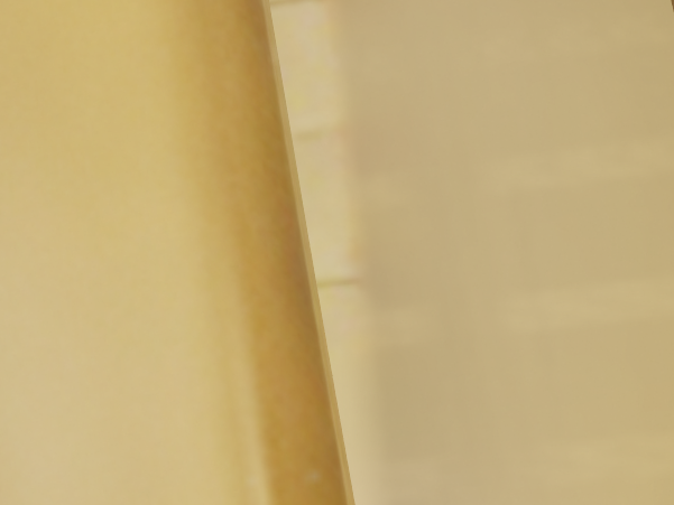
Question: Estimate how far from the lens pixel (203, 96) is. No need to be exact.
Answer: 74 cm

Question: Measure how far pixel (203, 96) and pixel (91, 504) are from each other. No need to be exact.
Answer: 24 cm

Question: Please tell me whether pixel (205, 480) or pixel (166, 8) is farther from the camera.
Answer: Pixel (166, 8)

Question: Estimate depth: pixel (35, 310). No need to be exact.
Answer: 70 cm

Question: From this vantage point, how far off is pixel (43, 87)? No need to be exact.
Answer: 75 cm

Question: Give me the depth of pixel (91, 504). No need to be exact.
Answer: 65 cm

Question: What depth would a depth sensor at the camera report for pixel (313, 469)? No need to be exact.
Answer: 66 cm

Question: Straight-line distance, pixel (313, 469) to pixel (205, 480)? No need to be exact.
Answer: 6 cm

